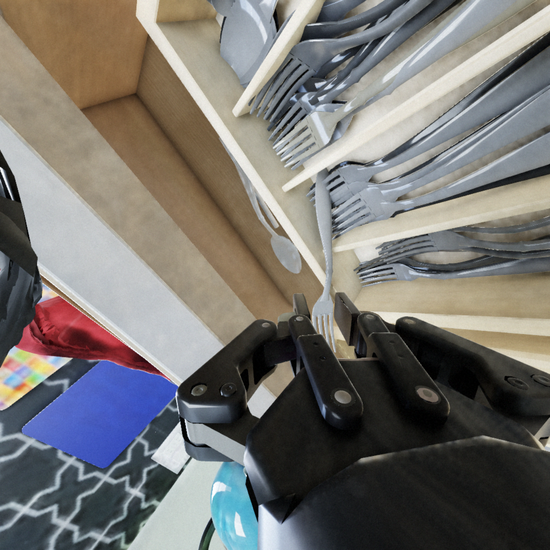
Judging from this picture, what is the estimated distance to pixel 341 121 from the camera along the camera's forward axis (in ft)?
0.503

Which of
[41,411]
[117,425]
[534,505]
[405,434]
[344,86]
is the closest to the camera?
[534,505]

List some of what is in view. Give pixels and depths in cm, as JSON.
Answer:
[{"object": "metal fork", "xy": [323, 305], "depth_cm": 22.0}]

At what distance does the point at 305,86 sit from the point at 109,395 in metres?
0.801

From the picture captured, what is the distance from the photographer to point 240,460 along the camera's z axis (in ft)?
0.229

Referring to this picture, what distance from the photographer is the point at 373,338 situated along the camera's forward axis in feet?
0.324

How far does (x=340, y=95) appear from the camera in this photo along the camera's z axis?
0.157 m

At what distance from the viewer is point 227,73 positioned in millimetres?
172

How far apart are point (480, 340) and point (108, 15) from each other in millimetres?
394

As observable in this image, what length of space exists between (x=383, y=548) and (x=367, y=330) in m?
0.089

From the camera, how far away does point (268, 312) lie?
0.411 meters

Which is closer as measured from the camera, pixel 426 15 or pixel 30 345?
pixel 426 15

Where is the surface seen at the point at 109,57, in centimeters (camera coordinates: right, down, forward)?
(-16.3, -21.5, 22.3)

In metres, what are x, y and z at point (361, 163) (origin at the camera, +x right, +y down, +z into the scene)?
(0.065, -0.084, 0.170)

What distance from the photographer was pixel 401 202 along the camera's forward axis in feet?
0.525

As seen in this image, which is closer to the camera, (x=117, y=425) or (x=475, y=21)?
(x=475, y=21)

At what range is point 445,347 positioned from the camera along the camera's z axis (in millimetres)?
100

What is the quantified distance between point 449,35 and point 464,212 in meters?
0.083
